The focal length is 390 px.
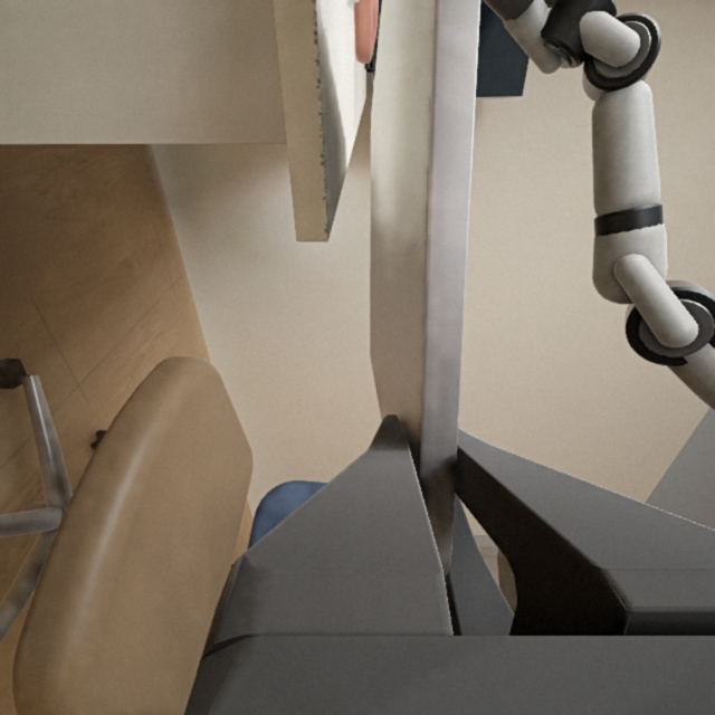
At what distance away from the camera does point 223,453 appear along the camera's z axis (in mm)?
868

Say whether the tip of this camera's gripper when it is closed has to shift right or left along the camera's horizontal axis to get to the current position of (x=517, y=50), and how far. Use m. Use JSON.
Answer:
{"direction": "right", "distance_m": 0.393}

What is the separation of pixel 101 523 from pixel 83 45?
20.76 inches

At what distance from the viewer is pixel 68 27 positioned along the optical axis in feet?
0.551

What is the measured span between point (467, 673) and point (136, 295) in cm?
153.5

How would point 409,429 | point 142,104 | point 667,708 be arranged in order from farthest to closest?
point 142,104, point 409,429, point 667,708

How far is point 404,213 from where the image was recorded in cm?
9.1

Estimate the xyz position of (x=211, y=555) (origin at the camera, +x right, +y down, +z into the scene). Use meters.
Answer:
(-0.301, 0.409, 0.808)

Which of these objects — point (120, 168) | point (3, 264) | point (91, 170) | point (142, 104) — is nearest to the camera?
point (142, 104)

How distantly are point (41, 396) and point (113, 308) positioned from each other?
45.8cm

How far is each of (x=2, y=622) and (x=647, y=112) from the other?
1.262m

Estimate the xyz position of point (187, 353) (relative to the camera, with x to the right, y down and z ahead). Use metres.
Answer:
(-0.747, -0.017, 1.715)

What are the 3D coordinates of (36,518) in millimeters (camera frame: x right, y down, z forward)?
(-633, 318, 771)

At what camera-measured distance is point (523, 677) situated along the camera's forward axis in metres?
0.027

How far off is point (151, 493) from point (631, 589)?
66.2cm

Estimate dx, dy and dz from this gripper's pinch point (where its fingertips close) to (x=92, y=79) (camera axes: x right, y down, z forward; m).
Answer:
(-0.135, -0.148, 0.068)

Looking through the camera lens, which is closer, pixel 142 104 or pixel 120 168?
pixel 142 104

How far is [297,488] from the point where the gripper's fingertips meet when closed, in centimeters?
103.4

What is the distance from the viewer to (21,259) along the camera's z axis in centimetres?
89.4

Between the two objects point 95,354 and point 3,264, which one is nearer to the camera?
point 3,264

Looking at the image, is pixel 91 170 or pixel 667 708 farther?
pixel 91 170

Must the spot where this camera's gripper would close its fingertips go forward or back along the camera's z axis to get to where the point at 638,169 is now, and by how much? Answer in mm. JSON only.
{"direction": "forward", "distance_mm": 292}

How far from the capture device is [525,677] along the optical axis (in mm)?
27

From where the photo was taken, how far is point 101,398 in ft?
3.827

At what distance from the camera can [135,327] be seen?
1334 millimetres

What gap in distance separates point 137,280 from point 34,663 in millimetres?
1158

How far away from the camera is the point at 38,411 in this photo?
82.2 centimetres
